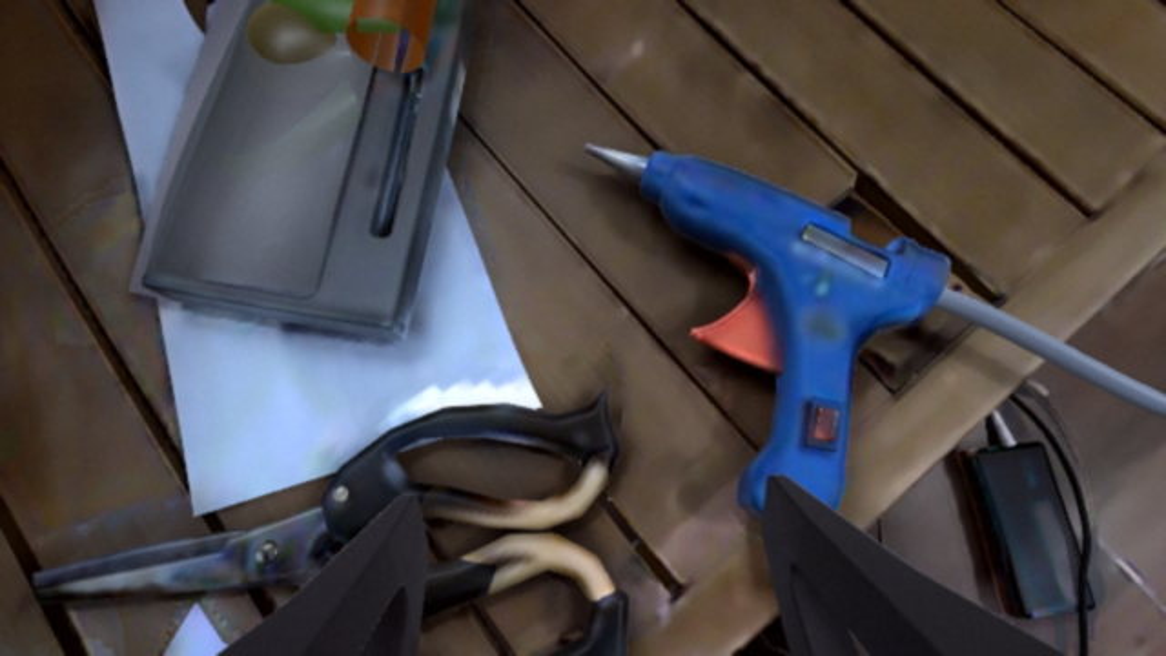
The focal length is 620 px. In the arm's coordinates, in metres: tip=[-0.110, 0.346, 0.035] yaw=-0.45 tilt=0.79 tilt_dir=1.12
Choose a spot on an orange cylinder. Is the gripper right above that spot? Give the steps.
Orange cylinder: pixel (416, 13)
Spot straight below the gripper: (589, 506)
Error right in the picture ≈ -0.049 m
Error up in the picture ≈ 0.161 m
Picture right, in the arm's axes = (cos(yaw), sin(yaw)) = (cos(-0.45), sin(-0.45)) = (0.900, -0.435)
Picture up, in the arm's axes = (-sin(yaw), cos(yaw)) = (0.435, 0.900)
Move = error right · picture right + error up · picture up = -0.049 · (0.900, -0.435) + 0.161 · (0.435, 0.900) = (0.026, 0.166) m
New position = tip + move = (-0.110, 0.346) + (0.026, 0.166) = (-0.084, 0.512) m
Length of the move = √(0.026² + 0.166²) = 0.168 m
Lined up (within 0.02 m)? 0.168 ≥ 0.02, so no
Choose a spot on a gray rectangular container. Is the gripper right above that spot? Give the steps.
Gray rectangular container: pixel (254, 161)
Spot straight below the gripper: (589, 506)
Error right in the picture ≈ -0.106 m
Error up in the picture ≈ 0.116 m
Picture right, in the arm's axes = (cos(yaw), sin(yaw)) = (cos(-0.45), sin(-0.45)) = (0.900, -0.435)
Picture up, in the arm's axes = (-sin(yaw), cos(yaw)) = (0.435, 0.900)
Move = error right · picture right + error up · picture up = -0.106 · (0.900, -0.435) + 0.116 · (0.435, 0.900) = (-0.045, 0.151) m
New position = tip + move = (-0.110, 0.346) + (-0.045, 0.151) = (-0.155, 0.497) m
Length of the move = √((-0.045)² + 0.151²) = 0.158 m
Lined up (within 0.02 m)? 0.158 ≥ 0.02, so no
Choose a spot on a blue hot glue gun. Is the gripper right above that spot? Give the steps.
Blue hot glue gun: pixel (747, 223)
Spot straight below the gripper: (589, 506)
Error right in the picture ≈ 0.055 m
Error up in the picture ≈ 0.084 m
Picture right, in the arm's axes = (cos(yaw), sin(yaw)) = (cos(-0.45), sin(-0.45)) = (0.900, -0.435)
Picture up, in the arm's axes = (-sin(yaw), cos(yaw)) = (0.435, 0.900)
Move = error right · picture right + error up · picture up = 0.055 · (0.900, -0.435) + 0.084 · (0.435, 0.900) = (0.086, 0.052) m
New position = tip + move = (-0.110, 0.346) + (0.086, 0.052) = (-0.024, 0.398) m
Length of the move = √(0.086² + 0.052²) = 0.100 m
Lined up (within 0.02 m)? 0.100 ≥ 0.02, so no
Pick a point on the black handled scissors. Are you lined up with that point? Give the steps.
Black handled scissors: pixel (277, 542)
Spot straight below the gripper: (589, 506)
Error right in the picture ≈ -0.098 m
Error up in the picture ≈ -0.005 m
Picture right, in the arm's axes = (cos(yaw), sin(yaw)) = (cos(-0.45), sin(-0.45)) = (0.900, -0.435)
Picture up, in the arm's axes = (-sin(yaw), cos(yaw)) = (0.435, 0.900)
Move = error right · picture right + error up · picture up = -0.098 · (0.900, -0.435) + (-0.005) · (0.435, 0.900) = (-0.090, 0.038) m
New position = tip + move = (-0.110, 0.346) + (-0.090, 0.038) = (-0.200, 0.384) m
Length of the move = √((-0.090)² + 0.038²) = 0.098 m
Lined up (within 0.02 m)? 0.098 ≥ 0.02, so no
